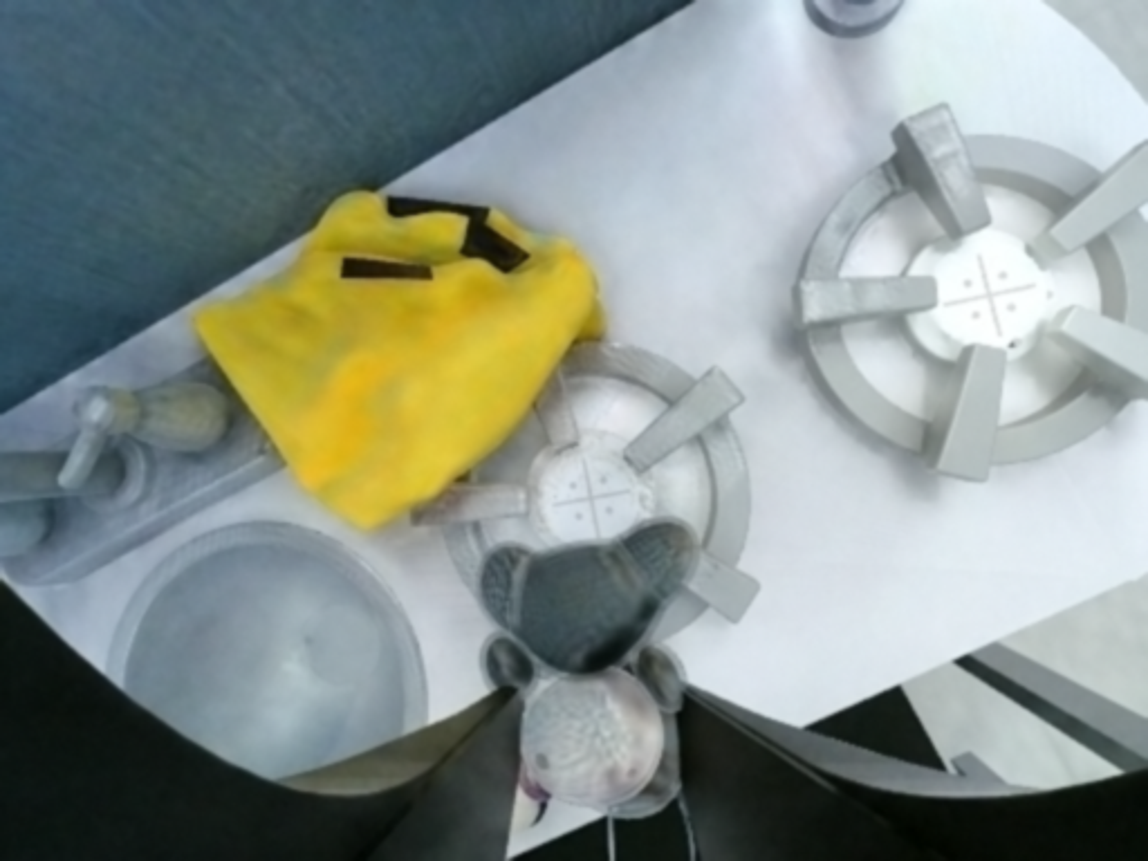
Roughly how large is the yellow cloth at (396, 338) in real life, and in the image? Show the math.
True span ≈ 13.6 cm
Endpoints: (273, 440), (528, 231)
Span in pixels = √((528 - 273)² + (440 - 231)²) = 330 px
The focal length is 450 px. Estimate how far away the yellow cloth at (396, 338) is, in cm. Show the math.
Depth = focal length · true span / span in pixels = 450 · 13.6 / 330 = 18.5 cm
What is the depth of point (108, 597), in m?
0.22
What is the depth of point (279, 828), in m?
0.02
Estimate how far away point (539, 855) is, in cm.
67.3
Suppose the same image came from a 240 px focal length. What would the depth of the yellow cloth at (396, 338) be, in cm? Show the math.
Depth = focal length · true span / span in pixels = 240 · 13.6 / 330 = 9.9 cm
